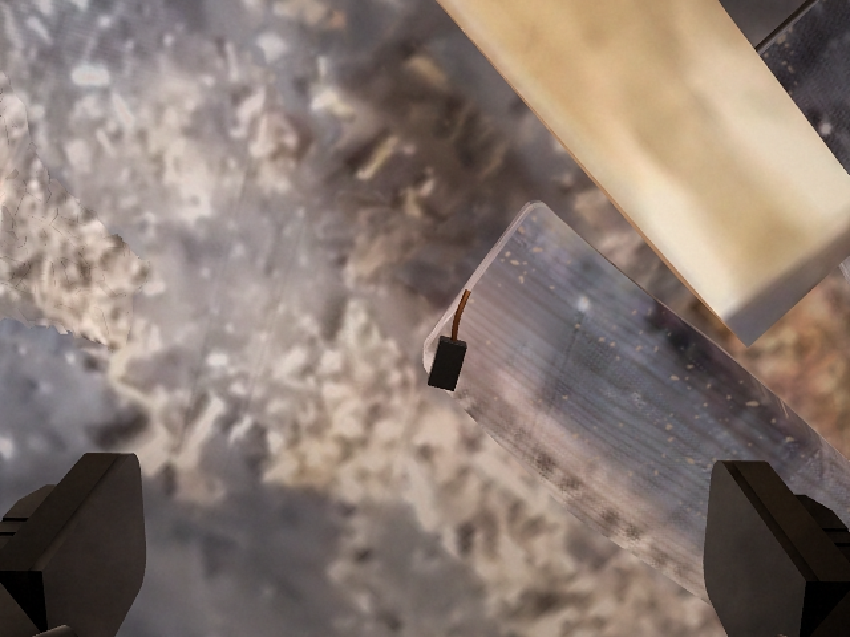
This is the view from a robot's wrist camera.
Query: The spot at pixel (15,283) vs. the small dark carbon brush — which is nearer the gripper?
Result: the small dark carbon brush
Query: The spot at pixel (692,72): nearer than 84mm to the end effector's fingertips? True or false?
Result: false
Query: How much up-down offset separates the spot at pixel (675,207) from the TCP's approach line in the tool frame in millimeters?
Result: 35mm up
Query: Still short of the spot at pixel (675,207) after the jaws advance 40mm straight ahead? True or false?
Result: true
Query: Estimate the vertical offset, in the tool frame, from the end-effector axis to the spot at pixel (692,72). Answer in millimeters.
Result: 63mm up
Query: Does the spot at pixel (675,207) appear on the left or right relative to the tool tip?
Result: right
